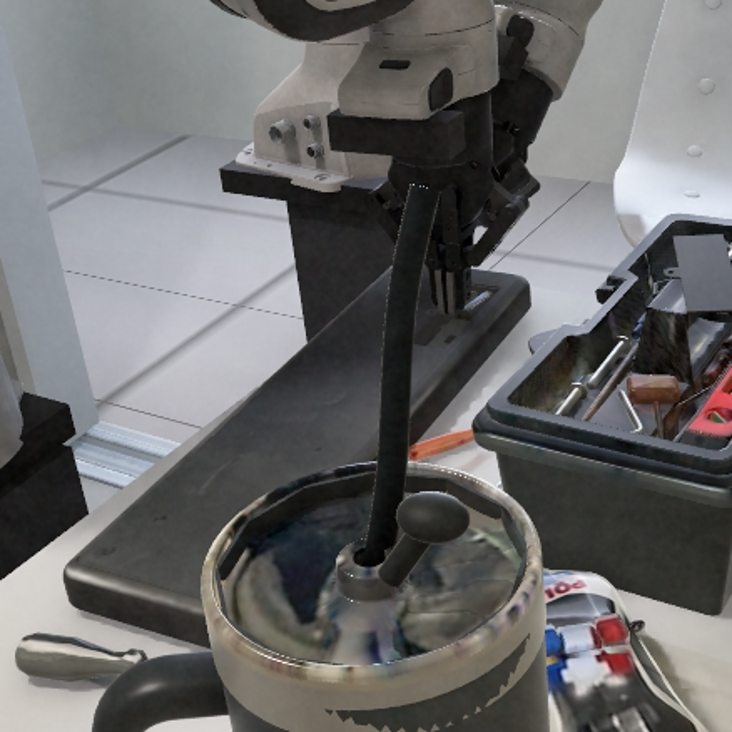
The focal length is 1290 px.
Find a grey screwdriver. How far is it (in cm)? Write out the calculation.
Position in the image: (45, 649)
Endpoints: (78, 681), (83, 640)
Apparent size = √((83 − 78)² + (681 − 640)²) = 41 px
Physical size ≈ 2.3 cm
Distance from the camera = focal length × physical size ÷ apparent size = 1290 × 2.3 ÷ 41 = 72.4 cm
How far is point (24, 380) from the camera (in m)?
2.406
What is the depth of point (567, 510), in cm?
73.6
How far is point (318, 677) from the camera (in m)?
0.338
